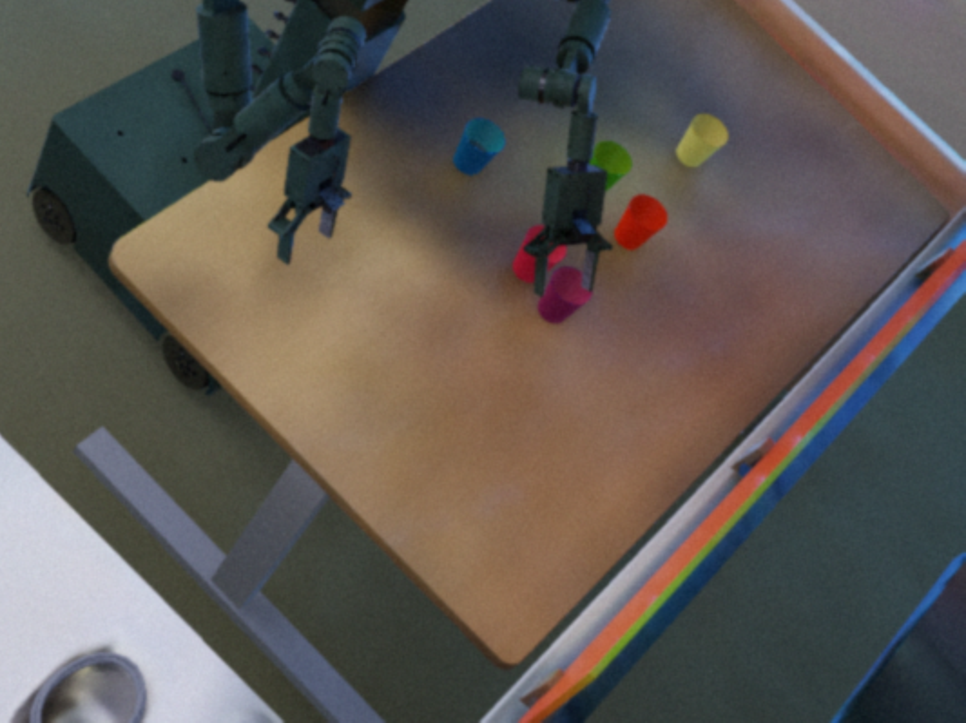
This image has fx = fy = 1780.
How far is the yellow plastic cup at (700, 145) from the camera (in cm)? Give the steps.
Physical span: about 10.4 cm
Opposite edges: (689, 166), (717, 118)
Apparent span = sqrt((717 - 689)^2 + (166 - 118)^2) = 56 px
Depth = focal length * physical span / apparent span = 1780 * 10.4 / 56 = 330.6 cm
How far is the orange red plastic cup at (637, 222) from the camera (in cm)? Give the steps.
Physical span: about 10.5 cm
Opposite edges: (618, 242), (659, 201)
Apparent span = sqrt((659 - 618)^2 + (242 - 201)^2) = 58 px
Depth = focal length * physical span / apparent span = 1780 * 10.5 / 58 = 322.2 cm
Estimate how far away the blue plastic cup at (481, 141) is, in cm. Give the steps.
Physical span: about 10.3 cm
Opposite edges: (466, 173), (492, 121)
Apparent span = sqrt((492 - 466)^2 + (173 - 121)^2) = 58 px
Depth = focal length * physical span / apparent span = 1780 * 10.3 / 58 = 316.1 cm
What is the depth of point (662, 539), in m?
2.90
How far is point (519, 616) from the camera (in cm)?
276.9
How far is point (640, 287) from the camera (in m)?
3.21
